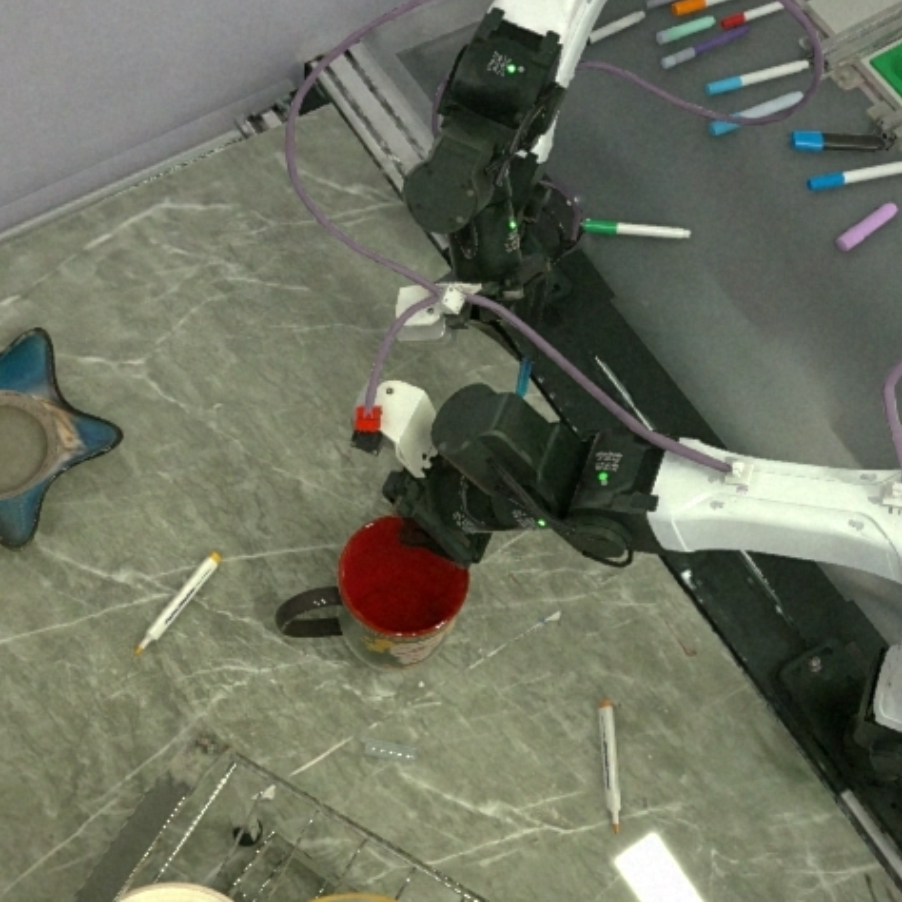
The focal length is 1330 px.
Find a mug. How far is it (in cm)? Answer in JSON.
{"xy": [391, 579], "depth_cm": 118.7}
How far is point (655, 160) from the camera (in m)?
1.438
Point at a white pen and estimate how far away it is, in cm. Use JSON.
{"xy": [170, 613], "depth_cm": 117.2}
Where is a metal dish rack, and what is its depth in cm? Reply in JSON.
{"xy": [143, 842], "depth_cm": 69.9}
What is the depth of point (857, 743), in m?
1.129
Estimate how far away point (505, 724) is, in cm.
116.9
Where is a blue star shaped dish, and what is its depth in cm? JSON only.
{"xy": [21, 413], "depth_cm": 123.9}
